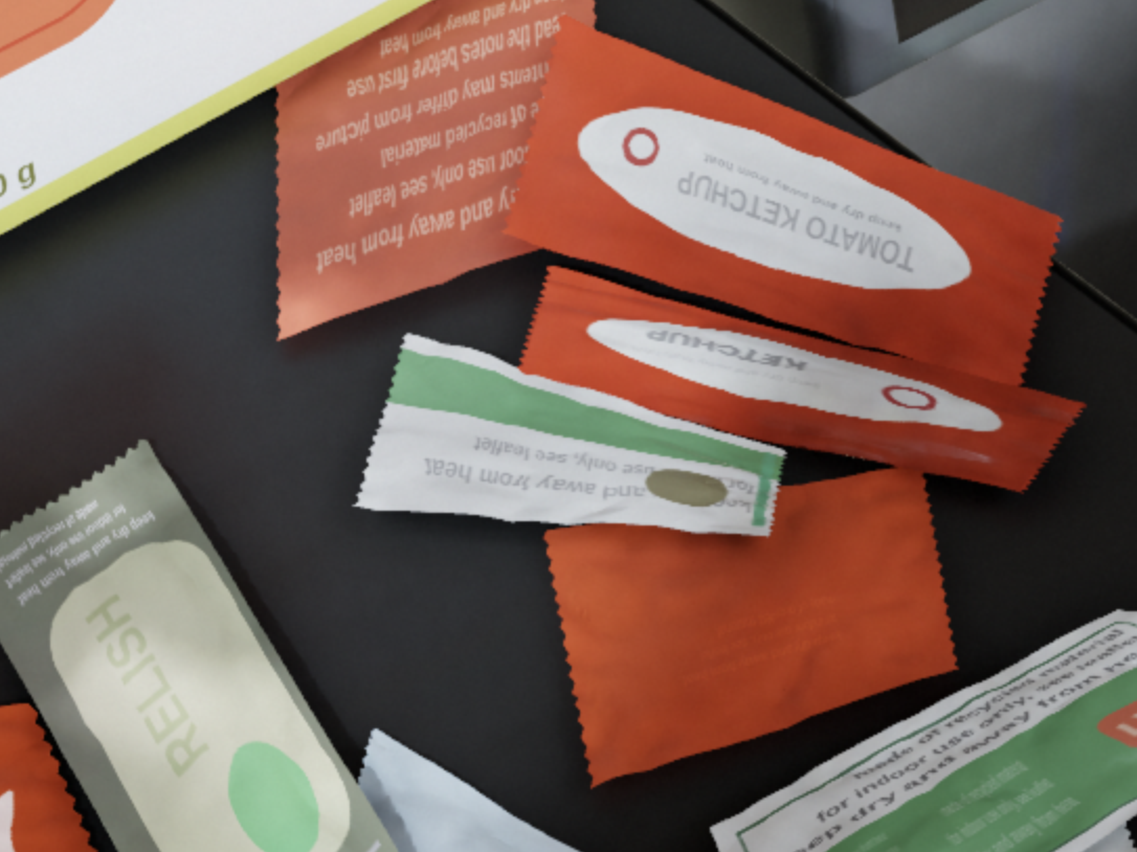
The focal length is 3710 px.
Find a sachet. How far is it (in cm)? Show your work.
Pixel: (465, 453)
Endpoints: (381, 419), (770, 513)
Size in the image = √((770 − 381)² + (513 − 419)²) = 400 px
Physical size ≈ 5.3 cm
Distance = focal length × physical size / size in the image = 3710 × 5.3 / 400 = 49.2 cm
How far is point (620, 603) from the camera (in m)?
0.46
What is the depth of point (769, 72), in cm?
53.3
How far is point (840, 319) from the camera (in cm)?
49.1
